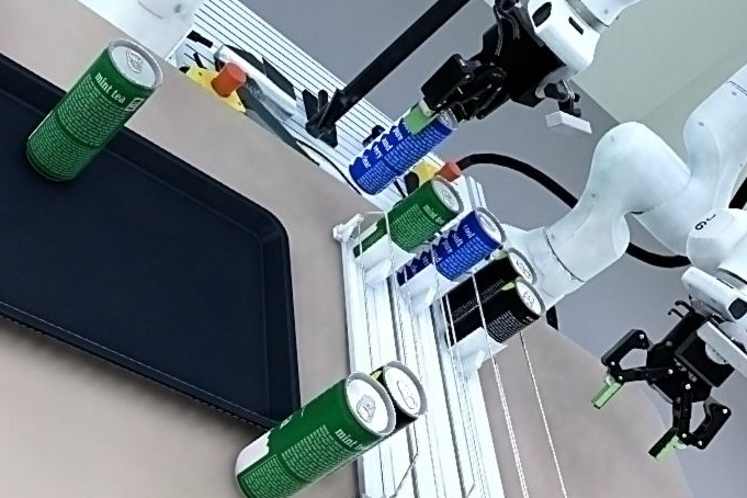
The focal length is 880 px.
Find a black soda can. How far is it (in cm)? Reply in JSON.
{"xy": [515, 298], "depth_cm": 101.0}
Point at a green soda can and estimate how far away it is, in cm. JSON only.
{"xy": [407, 215], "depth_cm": 99.5}
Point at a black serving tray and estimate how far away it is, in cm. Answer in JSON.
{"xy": [215, 326], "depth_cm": 80.3}
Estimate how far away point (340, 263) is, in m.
1.03
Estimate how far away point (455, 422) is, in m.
0.97
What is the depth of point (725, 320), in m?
1.02
